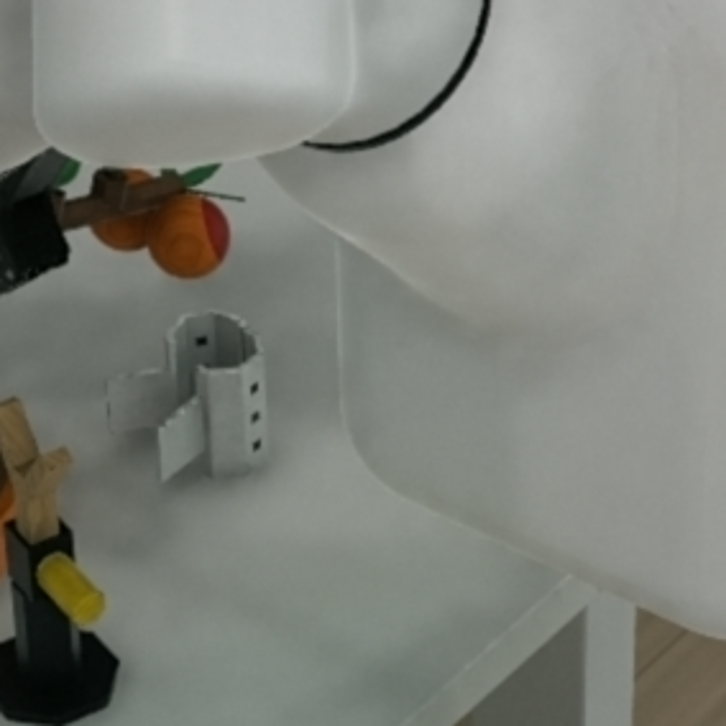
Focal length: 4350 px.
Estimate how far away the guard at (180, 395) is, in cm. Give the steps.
Actual size: about 6.6 cm
Edge pixels: (107, 399), (265, 392)
Size in the image = sqrt((265 - 107)^2 + (399 - 392)^2) = 158 px
Distance = focal length * actual size / size in the image = 4350 * 6.6 / 158 = 181.7 cm
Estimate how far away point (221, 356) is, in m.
1.815
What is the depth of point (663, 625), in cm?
284.3
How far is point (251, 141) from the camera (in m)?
1.098
